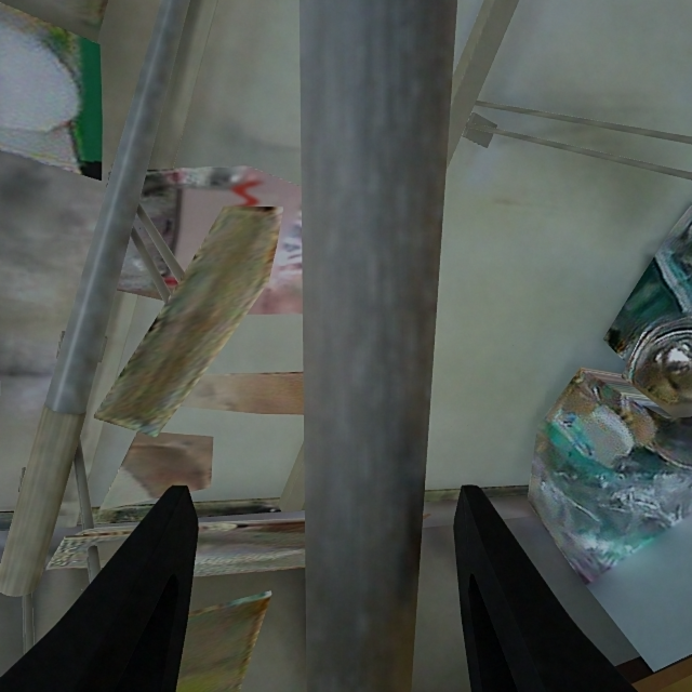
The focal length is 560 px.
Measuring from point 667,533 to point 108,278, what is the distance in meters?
0.756

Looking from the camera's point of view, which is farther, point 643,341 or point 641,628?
point 643,341

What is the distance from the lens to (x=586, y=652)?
0.226 feet

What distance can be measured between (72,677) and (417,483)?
0.051 m

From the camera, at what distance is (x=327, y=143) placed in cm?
6.3

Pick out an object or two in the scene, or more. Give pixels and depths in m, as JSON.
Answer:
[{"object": "grey ladle", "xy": [370, 541], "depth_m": 0.086}]

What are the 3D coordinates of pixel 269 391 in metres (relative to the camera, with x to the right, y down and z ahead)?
(-0.060, 0.036, 0.444)

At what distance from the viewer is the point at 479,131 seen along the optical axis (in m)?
0.557

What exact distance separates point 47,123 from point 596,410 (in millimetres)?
765

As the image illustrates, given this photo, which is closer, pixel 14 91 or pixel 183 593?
pixel 183 593

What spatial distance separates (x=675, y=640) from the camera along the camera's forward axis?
71.4 cm

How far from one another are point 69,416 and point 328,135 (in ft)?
0.990

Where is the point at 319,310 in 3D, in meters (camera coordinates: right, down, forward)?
(-0.003, -0.005, 0.072)

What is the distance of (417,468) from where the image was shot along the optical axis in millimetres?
84

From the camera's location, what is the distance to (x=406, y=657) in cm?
10.3

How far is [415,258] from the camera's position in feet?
0.223

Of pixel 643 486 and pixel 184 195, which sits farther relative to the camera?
pixel 643 486

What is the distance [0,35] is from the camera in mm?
304
